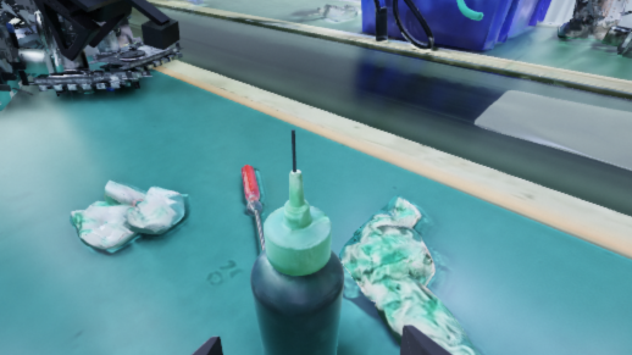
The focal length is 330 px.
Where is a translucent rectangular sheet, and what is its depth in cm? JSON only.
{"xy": [585, 131], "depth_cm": 35.4}
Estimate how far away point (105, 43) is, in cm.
48.6
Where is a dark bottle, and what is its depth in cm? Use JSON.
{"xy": [287, 317], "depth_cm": 10.8}
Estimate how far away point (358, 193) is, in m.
0.258
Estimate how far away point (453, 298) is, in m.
0.182
